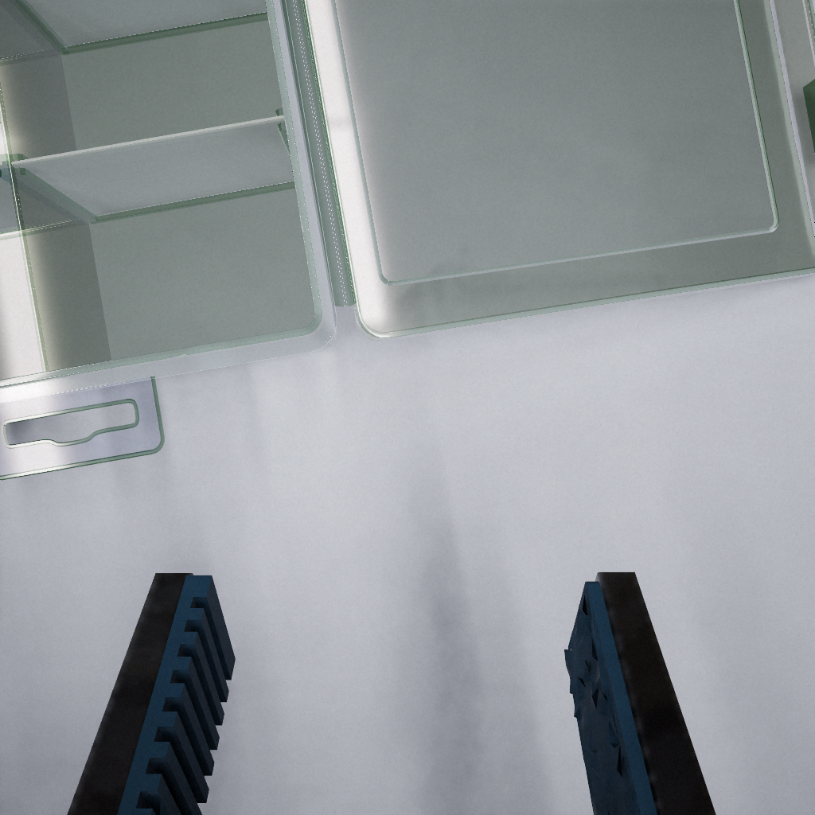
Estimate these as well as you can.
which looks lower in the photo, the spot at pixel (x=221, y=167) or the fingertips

the fingertips

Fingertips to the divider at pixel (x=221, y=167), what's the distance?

roughly 4.8 in

